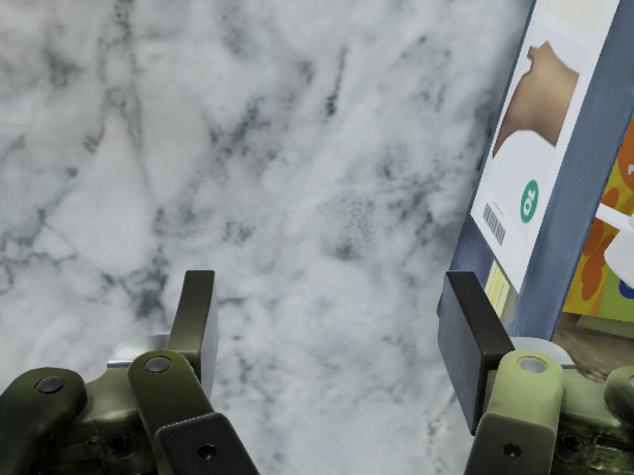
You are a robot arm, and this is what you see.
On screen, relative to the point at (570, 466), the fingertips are higher.
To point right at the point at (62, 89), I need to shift 0.106 m left and 0.013 m up.
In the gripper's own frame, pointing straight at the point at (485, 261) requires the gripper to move down.
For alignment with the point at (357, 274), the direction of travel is right.
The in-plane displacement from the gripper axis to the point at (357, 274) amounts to 0.026 m right and 0.077 m down.
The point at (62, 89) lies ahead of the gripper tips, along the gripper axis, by 0.155 m.
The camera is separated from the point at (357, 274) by 0.364 m.
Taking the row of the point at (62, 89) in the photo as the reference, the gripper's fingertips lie below it.
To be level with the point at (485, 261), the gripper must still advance 0.114 m.
